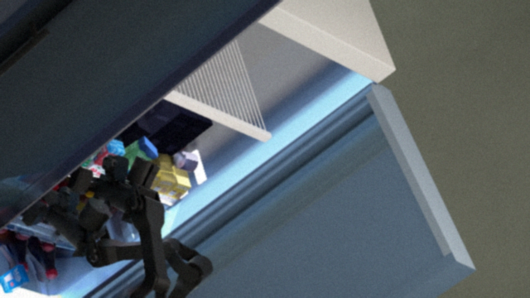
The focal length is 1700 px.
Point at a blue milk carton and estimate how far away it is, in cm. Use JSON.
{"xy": [19, 276], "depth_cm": 438.8}
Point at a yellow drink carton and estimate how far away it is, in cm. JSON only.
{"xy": [181, 181], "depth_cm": 430.1}
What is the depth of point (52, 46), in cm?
346.0
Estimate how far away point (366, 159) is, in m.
4.058
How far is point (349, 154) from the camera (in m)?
4.088
